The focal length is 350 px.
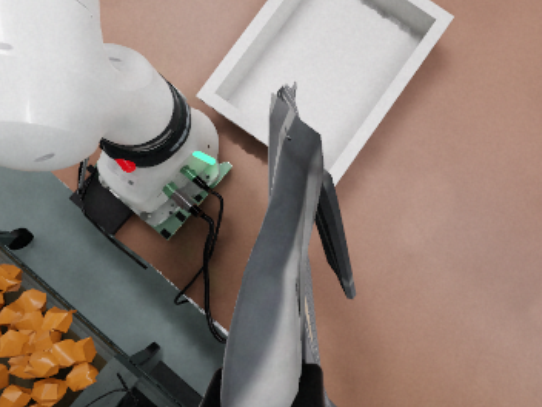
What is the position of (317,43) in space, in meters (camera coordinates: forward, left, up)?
(0.671, -0.094, 0.297)

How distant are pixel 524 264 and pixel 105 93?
679mm

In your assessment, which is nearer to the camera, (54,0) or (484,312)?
(54,0)

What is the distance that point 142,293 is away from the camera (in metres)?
1.419

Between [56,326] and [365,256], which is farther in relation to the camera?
[56,326]

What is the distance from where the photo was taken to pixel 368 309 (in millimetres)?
590

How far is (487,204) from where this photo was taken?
592 millimetres

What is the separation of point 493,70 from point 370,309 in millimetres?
506

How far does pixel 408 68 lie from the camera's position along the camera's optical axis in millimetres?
588

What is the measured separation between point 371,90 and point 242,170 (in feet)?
0.930

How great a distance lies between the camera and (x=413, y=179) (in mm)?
615

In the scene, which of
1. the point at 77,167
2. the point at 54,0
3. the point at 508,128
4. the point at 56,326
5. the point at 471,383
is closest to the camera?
the point at 54,0

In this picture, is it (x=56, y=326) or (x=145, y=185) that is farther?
(x=56, y=326)

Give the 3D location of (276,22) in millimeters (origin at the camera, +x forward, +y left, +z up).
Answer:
(658, -16, 324)

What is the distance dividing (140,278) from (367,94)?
115.9 cm

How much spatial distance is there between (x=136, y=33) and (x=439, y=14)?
557 millimetres

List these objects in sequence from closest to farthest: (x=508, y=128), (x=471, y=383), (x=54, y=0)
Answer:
(x=54, y=0), (x=471, y=383), (x=508, y=128)

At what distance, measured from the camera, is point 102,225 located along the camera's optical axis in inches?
25.82

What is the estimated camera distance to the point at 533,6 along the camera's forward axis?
638mm

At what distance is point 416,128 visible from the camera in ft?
2.064

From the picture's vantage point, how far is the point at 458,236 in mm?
590

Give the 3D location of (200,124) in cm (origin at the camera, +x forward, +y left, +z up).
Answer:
(59.8, 10.9, 12.7)

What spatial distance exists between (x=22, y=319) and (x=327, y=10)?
1.260 meters
